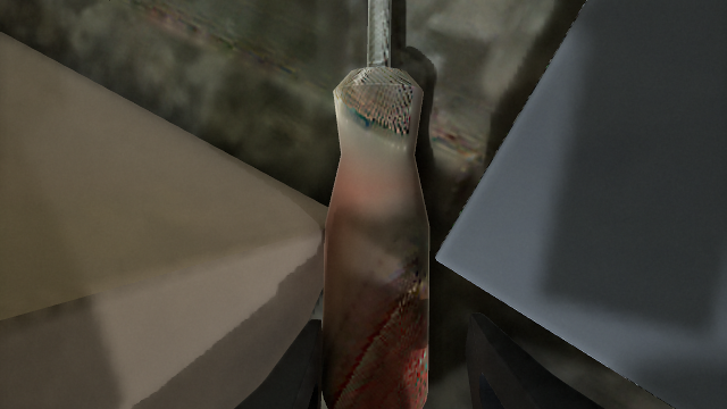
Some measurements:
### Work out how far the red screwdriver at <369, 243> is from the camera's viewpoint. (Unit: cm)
10.6

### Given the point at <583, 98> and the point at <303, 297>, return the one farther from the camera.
point at <303, 297>

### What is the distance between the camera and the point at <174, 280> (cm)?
6.7

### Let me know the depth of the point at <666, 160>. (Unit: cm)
6.2

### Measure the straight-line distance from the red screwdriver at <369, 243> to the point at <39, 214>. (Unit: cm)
6.2

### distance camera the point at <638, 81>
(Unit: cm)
6.2

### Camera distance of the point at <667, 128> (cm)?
6.1

